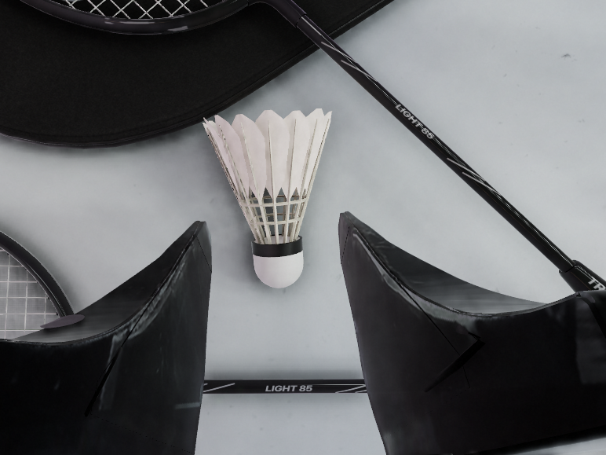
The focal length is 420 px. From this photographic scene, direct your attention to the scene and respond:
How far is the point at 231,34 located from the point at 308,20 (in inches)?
1.77

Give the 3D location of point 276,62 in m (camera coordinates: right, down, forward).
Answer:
(-0.015, -0.090, 0.226)

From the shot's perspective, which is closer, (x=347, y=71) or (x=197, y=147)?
(x=347, y=71)

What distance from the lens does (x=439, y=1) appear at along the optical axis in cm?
24.8

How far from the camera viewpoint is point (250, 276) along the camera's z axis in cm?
23.3

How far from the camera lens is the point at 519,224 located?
8.03 inches

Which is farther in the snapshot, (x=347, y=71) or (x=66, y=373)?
(x=347, y=71)

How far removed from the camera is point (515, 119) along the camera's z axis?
9.67 inches

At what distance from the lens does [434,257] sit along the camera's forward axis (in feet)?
0.783

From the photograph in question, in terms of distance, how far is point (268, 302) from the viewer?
233 mm

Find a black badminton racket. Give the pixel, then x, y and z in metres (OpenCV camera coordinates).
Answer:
(49, 284), at (-0.132, 0.029, 0.215)

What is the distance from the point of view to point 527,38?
0.817ft

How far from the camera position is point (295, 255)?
0.211 m

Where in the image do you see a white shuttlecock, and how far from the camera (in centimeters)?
[281, 161], 18.8 centimeters

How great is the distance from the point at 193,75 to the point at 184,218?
7.8 centimetres

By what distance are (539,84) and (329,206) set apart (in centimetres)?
14.3

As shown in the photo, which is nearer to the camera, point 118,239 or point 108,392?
point 108,392

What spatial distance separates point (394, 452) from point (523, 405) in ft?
0.234

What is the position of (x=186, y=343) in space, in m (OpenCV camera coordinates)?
(-0.031, 0.030, 0.111)
